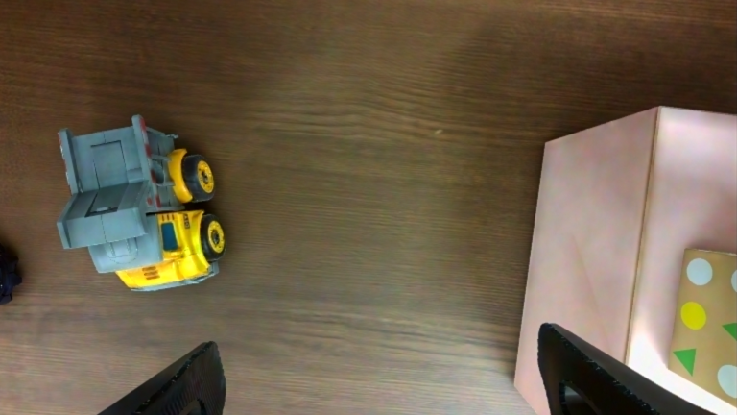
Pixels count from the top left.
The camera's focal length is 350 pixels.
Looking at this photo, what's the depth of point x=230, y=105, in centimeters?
~25.6 centimeters
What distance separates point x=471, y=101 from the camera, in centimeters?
~25.7 centimeters
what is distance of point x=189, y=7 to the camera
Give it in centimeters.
~25.5 centimeters
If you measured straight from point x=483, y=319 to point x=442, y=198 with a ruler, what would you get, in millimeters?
~95 millimeters
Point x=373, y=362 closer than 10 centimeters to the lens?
No
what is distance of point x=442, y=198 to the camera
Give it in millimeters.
~258 millimeters
